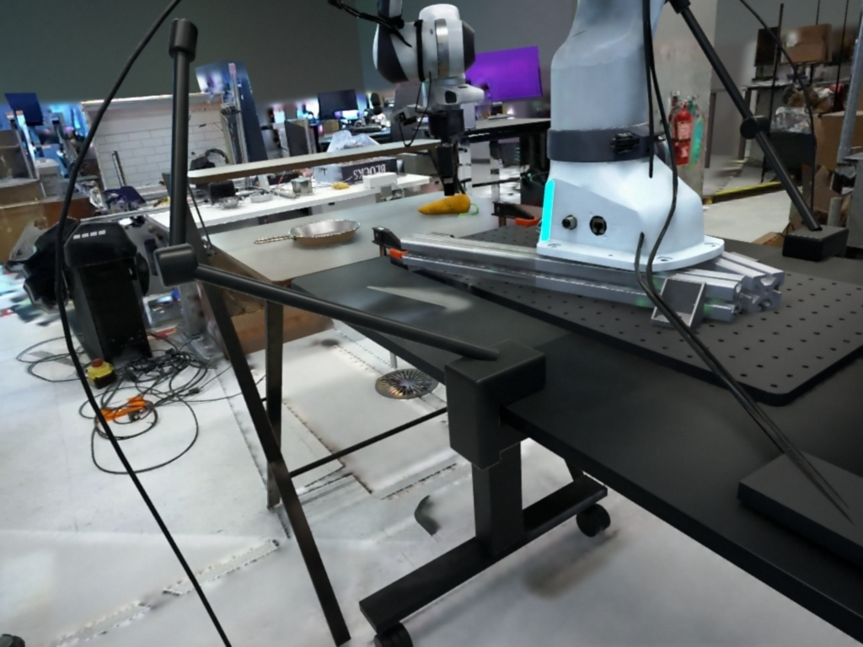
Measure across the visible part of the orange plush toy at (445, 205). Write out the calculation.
Actual span ≈ 11.2 cm
Edges: (425, 205), (476, 205)
Span in pixels = 476 − 425 = 51 px
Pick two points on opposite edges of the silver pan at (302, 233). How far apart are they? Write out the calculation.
Actual span ≈ 18.7 cm
Edges: (253, 240), (356, 229)
Span in pixels = √((356 − 253)² + (240 − 229)²) = 104 px
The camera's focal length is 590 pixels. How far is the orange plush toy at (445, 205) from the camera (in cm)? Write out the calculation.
Distance = focal length × actual span ÷ span in pixels = 590 × 11.2 ÷ 51 = 129.6 cm
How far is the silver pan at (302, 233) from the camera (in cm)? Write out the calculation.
Distance = focal length × actual span ÷ span in pixels = 590 × 18.7 ÷ 104 = 106.1 cm
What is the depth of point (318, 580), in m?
1.127
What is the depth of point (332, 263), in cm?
98.7
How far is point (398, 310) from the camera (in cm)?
74.5
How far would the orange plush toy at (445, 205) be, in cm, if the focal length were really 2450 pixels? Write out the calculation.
Distance = focal length × actual span ÷ span in pixels = 2450 × 11.2 ÷ 51 = 538.0 cm
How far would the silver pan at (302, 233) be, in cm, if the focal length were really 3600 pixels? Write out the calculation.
Distance = focal length × actual span ÷ span in pixels = 3600 × 18.7 ÷ 104 = 647.3 cm
